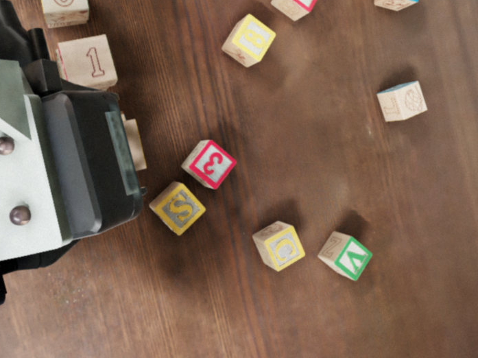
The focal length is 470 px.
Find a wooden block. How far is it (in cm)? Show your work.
Pixel: (404, 103)
Edge pixels: (381, 108), (423, 95)
Apparent size = √((423 − 381)² + (108 − 95)²) = 44 px
True size ≈ 4.0 cm
Depth = focal length × true size / apparent size = 470 × 4.0 / 44 = 42.7 cm
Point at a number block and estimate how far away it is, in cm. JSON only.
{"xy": [198, 163], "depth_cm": 37.8}
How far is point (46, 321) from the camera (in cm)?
36.6
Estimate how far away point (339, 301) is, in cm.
44.9
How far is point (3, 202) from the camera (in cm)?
13.1
